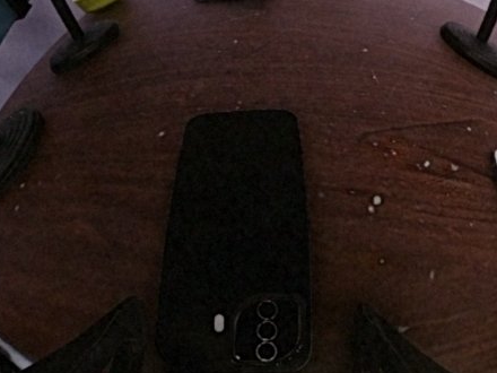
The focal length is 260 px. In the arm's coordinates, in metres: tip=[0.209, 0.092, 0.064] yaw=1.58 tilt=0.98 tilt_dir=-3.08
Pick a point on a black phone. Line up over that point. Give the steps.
Black phone: at (227, 267)
Spot straight below the gripper: (248, 315)
Gap right in the picture ≈ -0.011 m
Gap up in the picture ≈ 0.022 m
Picture right, in the arm's axes = (cos(yaw), sin(yaw)) = (cos(1.58), sin(1.58)) = (-0.009, 1.000)
Picture up, in the arm's axes = (-sin(yaw), cos(yaw)) = (-1.000, -0.009)
Move = gap right * picture right + gap up * picture up = -0.011 * (-0.009, 1.000) + 0.022 * (-1.000, -0.009) = (-0.022, -0.011) m
New position = tip + move = (0.209, 0.092) + (-0.022, -0.011) = (0.187, 0.081) m
Distance to move = sqrt((-0.022)^2 + (-0.011)^2) = 0.025 m
Lined up already (within 0.02 m)? 0.025 >= 0.02, so no
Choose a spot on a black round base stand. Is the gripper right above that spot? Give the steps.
Black round base stand: at (489, 52)
Spot straight below the gripper: (248, 315)
Gap right in the picture ≈ 0.285 m
Gap up in the picture ≈ 0.249 m
Picture right, in the arm's axes = (cos(yaw), sin(yaw)) = (cos(1.58), sin(1.58)) = (-0.009, 1.000)
Picture up, in the arm's axes = (-sin(yaw), cos(yaw)) = (-1.000, -0.009)
Move = gap right * picture right + gap up * picture up = 0.285 * (-0.009, 1.000) + 0.249 * (-1.000, -0.009) = (-0.252, 0.283) m
New position = tip + move = (0.209, 0.092) + (-0.252, 0.283) = (-0.043, 0.375) m
Distance to move = sqrt((-0.252)^2 + 0.283^2) = 0.379 m
Lined up (within 0.02 m)? 0.379 >= 0.02, so no
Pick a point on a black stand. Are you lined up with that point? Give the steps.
Black stand: at (0, 149)
Spot straight below the gripper: (248, 315)
Gap right in the picture ≈ -0.240 m
Gap up in the picture ≈ 0.116 m
Picture right, in the arm's axes = (cos(yaw), sin(yaw)) = (cos(1.58), sin(1.58)) = (-0.009, 1.000)
Picture up, in the arm's axes = (-sin(yaw), cos(yaw)) = (-1.000, -0.009)
Move = gap right * picture right + gap up * picture up = -0.240 * (-0.009, 1.000) + 0.116 * (-1.000, -0.009) = (-0.114, -0.241) m
New position = tip + move = (0.209, 0.092) + (-0.114, -0.241) = (0.095, -0.149) m
Distance to move = sqrt((-0.114)^2 + (-0.241)^2) = 0.267 m
Lined up (within 0.02 m)? 0.267 >= 0.02, so no
